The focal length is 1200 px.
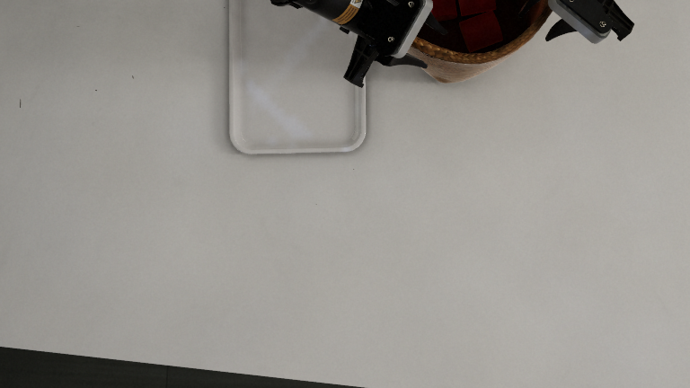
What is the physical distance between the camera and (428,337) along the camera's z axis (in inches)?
66.22

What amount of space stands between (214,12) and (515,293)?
593 mm

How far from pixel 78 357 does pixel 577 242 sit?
122.1 centimetres

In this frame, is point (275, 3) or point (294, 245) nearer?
point (275, 3)

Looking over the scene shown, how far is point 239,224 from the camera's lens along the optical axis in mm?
1720

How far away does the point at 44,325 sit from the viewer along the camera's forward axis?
1.731 m

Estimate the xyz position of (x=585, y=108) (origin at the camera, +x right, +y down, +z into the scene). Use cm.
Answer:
(33.8, -12.1, 169.2)

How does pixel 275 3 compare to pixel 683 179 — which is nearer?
pixel 275 3

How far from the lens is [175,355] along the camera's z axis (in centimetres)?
171.1

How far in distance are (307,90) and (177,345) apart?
409 mm

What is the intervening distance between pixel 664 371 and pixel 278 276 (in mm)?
551

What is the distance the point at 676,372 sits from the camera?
1649 mm

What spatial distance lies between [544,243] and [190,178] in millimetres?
511

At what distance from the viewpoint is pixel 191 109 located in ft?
5.713

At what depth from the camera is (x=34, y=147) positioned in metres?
1.756

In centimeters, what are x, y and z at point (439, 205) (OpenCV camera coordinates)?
(13.4, 1.6, 169.7)

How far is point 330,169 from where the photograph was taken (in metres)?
1.716

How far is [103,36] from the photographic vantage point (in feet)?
5.783

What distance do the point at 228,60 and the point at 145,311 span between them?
0.380 metres

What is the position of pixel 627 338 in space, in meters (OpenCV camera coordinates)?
(0.390, 0.199, 1.658)
